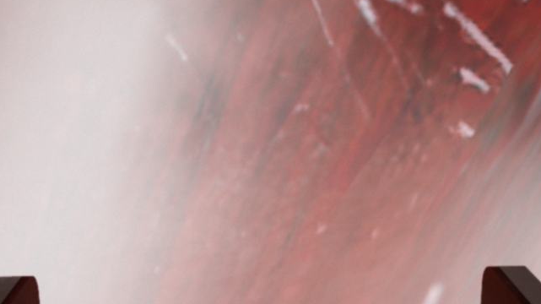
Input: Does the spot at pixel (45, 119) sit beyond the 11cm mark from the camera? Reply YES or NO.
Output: YES
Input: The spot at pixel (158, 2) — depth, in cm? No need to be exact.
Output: roughly 21cm
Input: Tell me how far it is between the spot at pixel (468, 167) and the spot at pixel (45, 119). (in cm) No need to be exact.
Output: roughly 13cm
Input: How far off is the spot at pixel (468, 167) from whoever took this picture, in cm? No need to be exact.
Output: roughly 22cm
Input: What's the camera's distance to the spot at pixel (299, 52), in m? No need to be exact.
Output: roughly 0.22m
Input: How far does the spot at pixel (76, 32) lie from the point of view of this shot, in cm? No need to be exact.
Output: roughly 21cm
